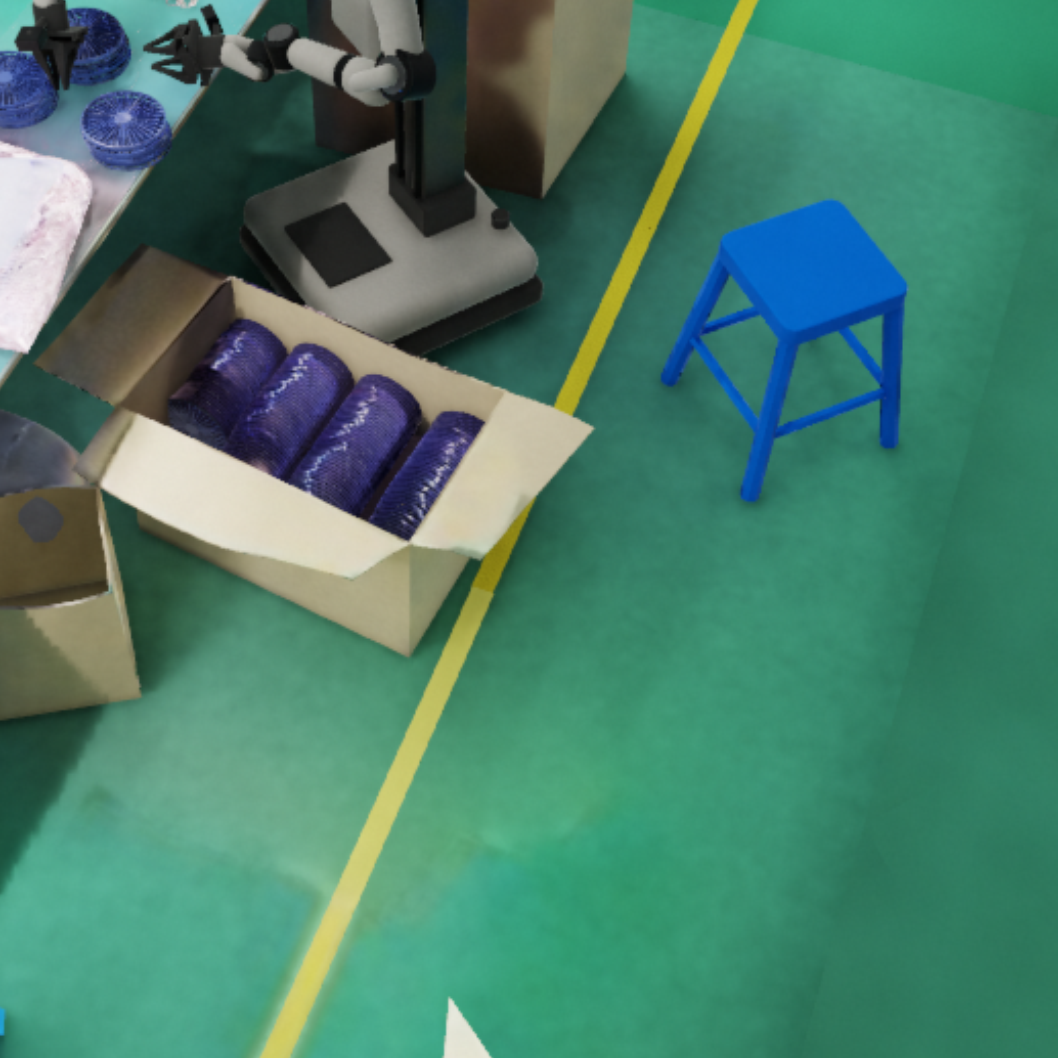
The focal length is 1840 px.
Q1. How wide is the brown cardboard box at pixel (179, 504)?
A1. 1.7 feet

